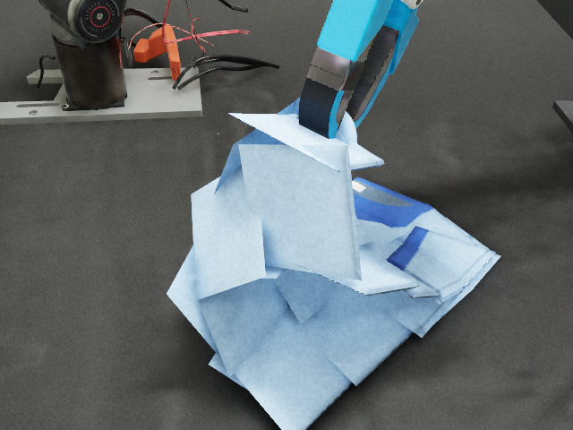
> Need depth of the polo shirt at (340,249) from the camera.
approx. 14.1 inches
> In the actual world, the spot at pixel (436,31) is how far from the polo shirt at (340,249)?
approx. 26.0 inches
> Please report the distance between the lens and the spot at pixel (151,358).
approx. 19.7 inches
